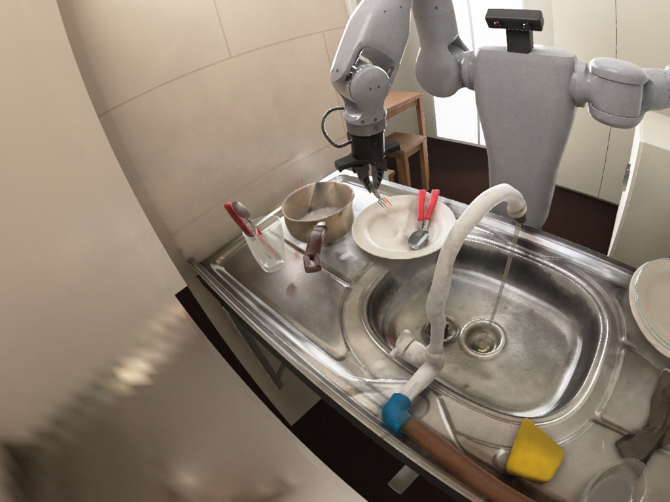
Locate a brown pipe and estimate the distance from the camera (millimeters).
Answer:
(450,457), 337 millimeters

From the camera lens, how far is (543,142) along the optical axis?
0.569 metres

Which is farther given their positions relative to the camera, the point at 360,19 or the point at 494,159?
the point at 494,159

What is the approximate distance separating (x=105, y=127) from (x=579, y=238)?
2.450 metres

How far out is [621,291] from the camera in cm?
48.5

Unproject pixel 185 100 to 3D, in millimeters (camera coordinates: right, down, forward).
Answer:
(-331, -333, 648)

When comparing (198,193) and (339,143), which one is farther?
(339,143)

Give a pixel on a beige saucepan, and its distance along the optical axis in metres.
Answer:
(317, 202), 0.894 metres

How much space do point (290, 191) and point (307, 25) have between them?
1.571 ft

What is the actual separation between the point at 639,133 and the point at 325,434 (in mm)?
2051

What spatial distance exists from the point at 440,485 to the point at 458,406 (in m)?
0.119

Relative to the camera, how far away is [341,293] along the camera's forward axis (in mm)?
654

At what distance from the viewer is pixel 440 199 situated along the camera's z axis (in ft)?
2.659

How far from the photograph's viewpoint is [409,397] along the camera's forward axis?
424 mm

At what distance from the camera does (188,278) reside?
80.8 centimetres

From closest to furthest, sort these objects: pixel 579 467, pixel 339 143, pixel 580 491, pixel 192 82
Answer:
pixel 580 491, pixel 579 467, pixel 192 82, pixel 339 143

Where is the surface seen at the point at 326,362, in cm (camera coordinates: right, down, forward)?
(-1.3, 18.2, 53.2)

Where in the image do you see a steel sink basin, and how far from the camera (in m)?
[527,280], 0.635 m

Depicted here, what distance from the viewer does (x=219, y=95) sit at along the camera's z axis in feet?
2.294

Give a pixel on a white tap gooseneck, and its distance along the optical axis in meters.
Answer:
[477,208], 0.316 meters

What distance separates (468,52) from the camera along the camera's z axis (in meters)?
0.605
